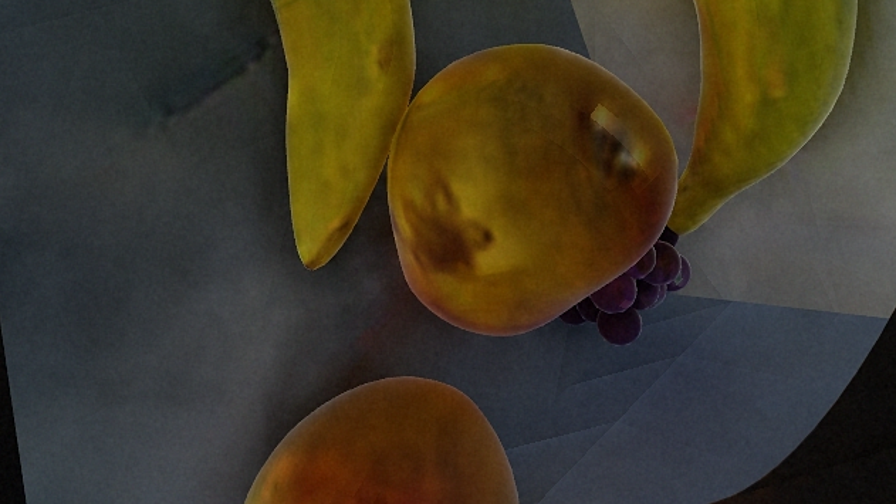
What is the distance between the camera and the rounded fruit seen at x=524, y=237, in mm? 130
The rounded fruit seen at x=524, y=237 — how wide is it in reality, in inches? 2.8
